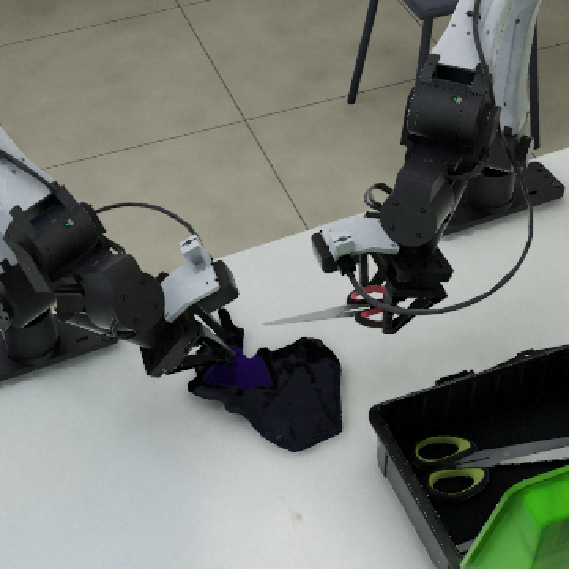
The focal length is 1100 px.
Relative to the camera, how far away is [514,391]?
120.1cm

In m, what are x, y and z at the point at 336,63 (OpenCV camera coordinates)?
(0.141, -0.598, 2.983)

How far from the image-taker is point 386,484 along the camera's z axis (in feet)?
3.825

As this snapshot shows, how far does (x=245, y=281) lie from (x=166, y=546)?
0.385 m

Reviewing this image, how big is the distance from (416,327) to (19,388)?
0.474 metres

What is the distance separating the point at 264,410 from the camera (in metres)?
1.222

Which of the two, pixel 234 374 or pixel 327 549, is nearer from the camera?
pixel 327 549

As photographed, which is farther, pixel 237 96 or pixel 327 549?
pixel 237 96

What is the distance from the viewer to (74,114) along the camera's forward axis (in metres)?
2.848

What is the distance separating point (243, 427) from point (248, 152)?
1578 millimetres

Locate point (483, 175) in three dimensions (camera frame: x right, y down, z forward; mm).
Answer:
(250, -138, 1405)

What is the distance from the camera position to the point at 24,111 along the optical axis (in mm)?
2863

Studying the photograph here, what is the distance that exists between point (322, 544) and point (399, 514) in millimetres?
87

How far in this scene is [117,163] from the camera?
2.700m

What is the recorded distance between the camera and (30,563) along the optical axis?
43.40 inches

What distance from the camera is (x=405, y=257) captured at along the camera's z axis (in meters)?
1.145

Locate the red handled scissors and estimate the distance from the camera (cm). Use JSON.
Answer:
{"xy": [334, 312], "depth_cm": 120.6}

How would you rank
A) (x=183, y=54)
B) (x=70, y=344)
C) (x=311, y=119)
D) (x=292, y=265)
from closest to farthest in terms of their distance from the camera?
(x=70, y=344), (x=292, y=265), (x=311, y=119), (x=183, y=54)
